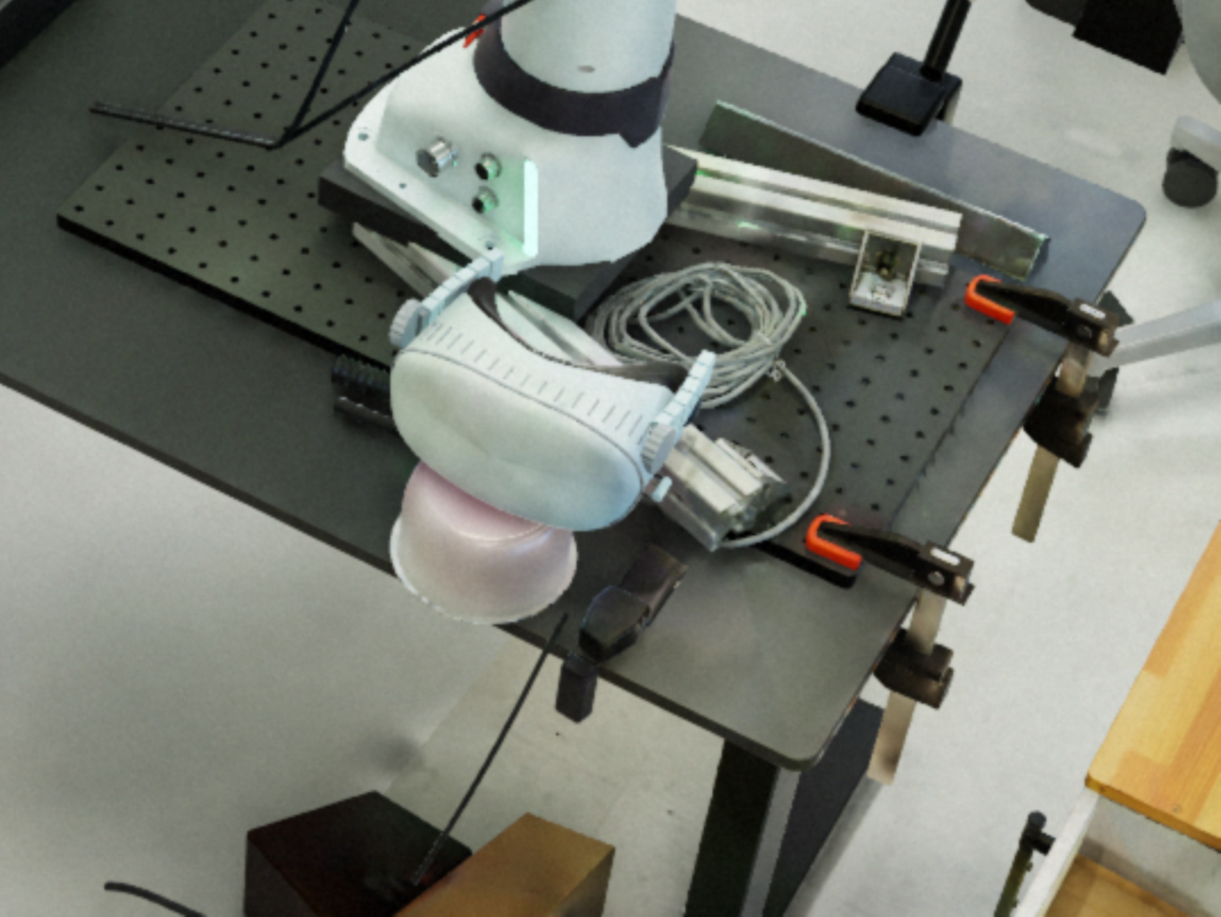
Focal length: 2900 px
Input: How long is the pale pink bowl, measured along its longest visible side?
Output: about 0.11 m
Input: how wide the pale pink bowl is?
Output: about 0.08 m
